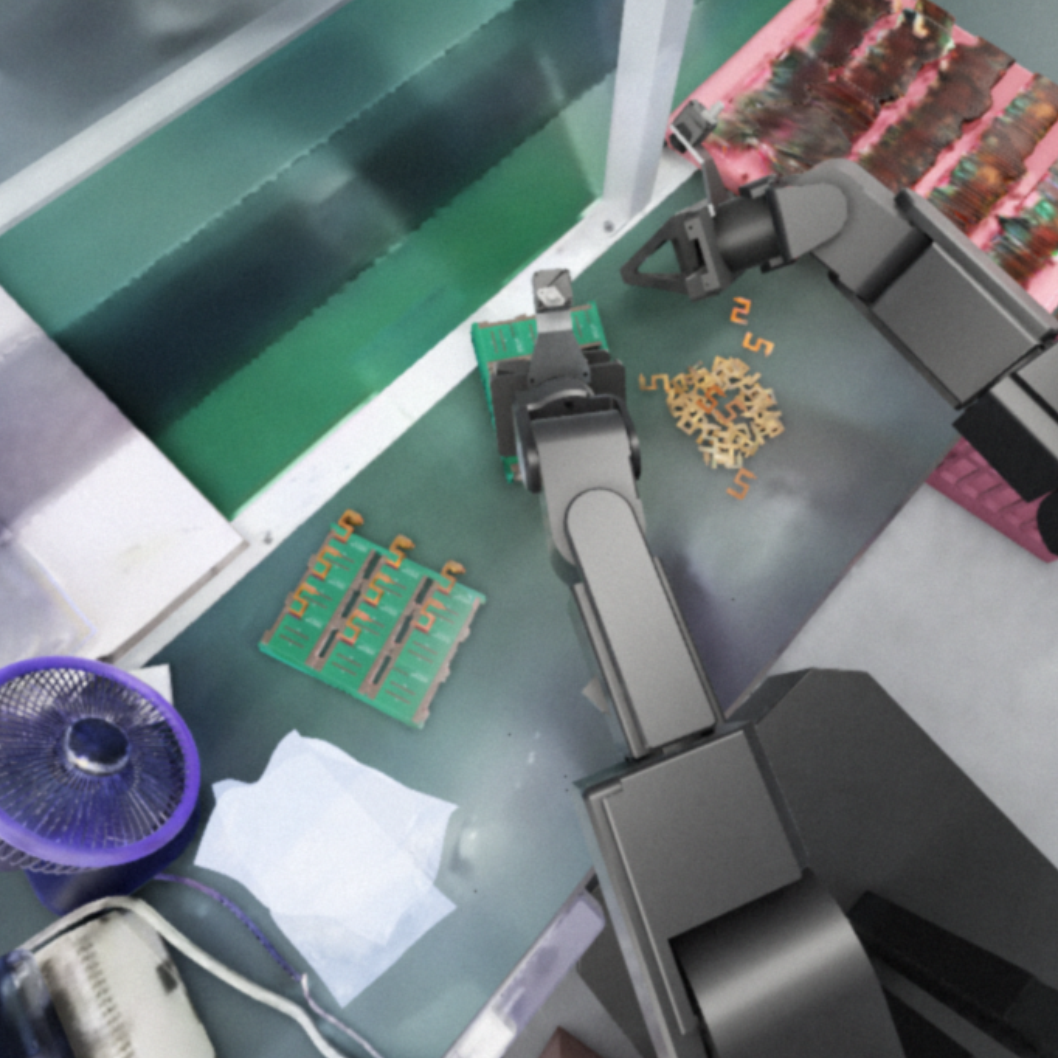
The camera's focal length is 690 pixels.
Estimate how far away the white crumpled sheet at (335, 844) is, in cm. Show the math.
Actual size: about 17.0 cm
Endpoints: (263, 774), (425, 932)
Apparent size = sqrt((425 - 263)^2 + (932 - 774)^2) = 226 px
Depth = focal length * actual size / apparent size = 690 * 17.0 / 226 = 51.9 cm
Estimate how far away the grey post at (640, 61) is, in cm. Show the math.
Actual size: about 5.1 cm
Endpoints: (617, 59), (679, 66)
Apparent size = sqrt((679 - 617)^2 + (66 - 59)^2) = 62 px
Depth = focal length * actual size / apparent size = 690 * 5.1 / 62 = 56.8 cm
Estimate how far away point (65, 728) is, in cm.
40.5
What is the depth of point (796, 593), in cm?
59.9
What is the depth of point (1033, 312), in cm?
45.8
